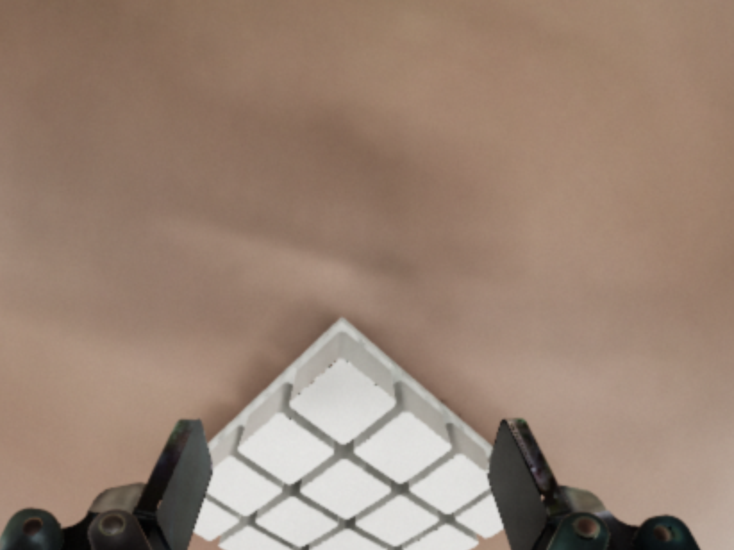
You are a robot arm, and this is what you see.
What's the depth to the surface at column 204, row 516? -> About 16.4 centimeters.
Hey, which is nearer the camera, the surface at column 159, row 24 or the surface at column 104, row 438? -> The surface at column 159, row 24.
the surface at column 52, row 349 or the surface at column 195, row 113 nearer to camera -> The surface at column 195, row 113.
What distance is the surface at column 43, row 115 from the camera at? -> About 13.0 centimeters.
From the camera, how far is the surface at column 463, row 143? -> About 14.3 centimeters.
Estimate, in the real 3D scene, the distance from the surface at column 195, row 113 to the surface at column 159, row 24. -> About 3.8 centimeters.
